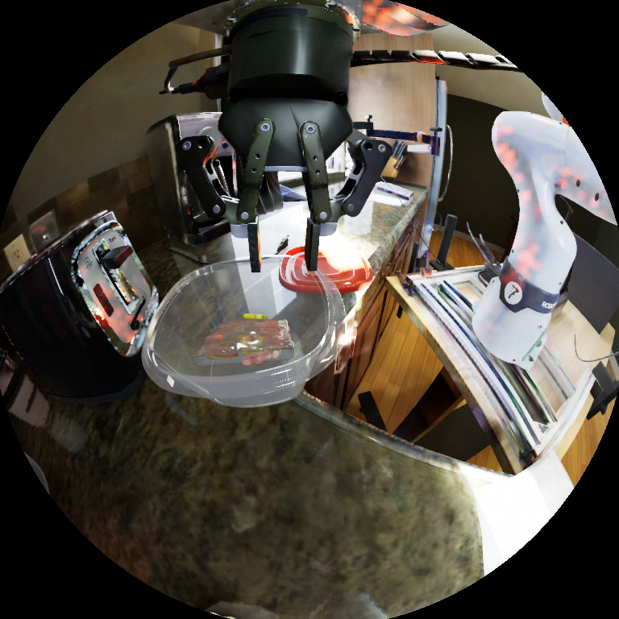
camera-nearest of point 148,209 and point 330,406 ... Point 330,406.
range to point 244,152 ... 0.104 metres.
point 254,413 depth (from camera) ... 0.186 metres.
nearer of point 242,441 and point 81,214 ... Point 242,441.
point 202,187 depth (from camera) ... 0.109 metres.
